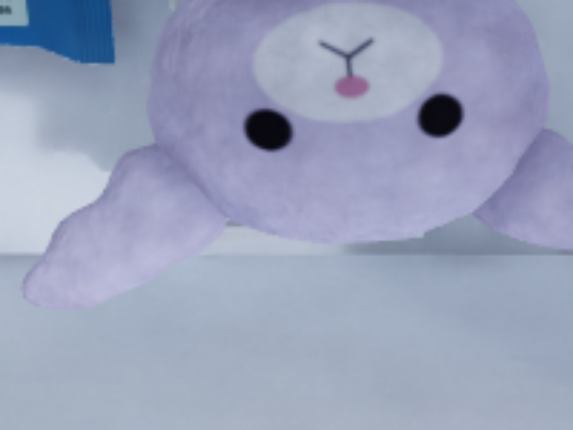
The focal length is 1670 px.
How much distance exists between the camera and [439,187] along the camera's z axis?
290 millimetres

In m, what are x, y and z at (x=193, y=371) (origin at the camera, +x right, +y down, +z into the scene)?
(-0.019, 0.032, 0.339)

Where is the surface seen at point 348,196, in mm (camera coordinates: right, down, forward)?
(11, -3, 289)

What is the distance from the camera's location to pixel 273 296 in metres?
0.37

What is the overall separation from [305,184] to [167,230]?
0.086ft

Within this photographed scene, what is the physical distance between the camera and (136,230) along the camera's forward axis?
0.961ft

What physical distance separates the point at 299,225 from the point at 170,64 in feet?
0.12

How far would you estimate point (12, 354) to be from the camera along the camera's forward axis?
0.35 meters

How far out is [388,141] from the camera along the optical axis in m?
0.28

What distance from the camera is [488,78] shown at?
0.929 ft

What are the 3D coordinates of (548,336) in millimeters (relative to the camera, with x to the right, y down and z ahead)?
(55, 26, 351)

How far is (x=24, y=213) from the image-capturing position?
0.38 meters

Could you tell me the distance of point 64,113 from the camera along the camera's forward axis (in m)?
0.37

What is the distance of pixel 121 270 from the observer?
29.5 cm
